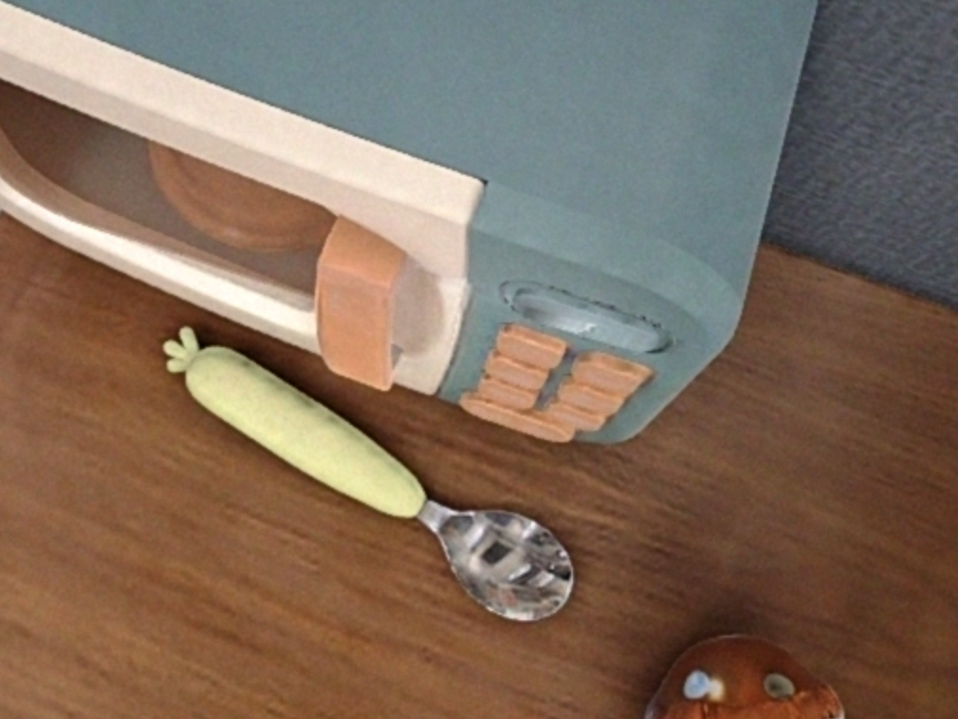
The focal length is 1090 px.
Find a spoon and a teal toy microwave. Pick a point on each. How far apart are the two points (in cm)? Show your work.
Spoon: pixel (494, 562), depth ≈ 35.3 cm
Teal toy microwave: pixel (156, 99), depth ≈ 23.8 cm
Difference across the image ≈ 15.4 cm
Depth difference = 35.3 - 23.8 = 11.5 cm
Total distance = sqrt(difference across the image^2 + depth difference^2) = sqrt(15.4^2 + 11.5^2) = 19.2 cm
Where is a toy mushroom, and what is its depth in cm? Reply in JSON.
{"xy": [773, 718], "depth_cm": 29.5}
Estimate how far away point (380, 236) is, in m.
0.258
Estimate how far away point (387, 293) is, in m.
0.257
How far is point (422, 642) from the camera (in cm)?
34.5
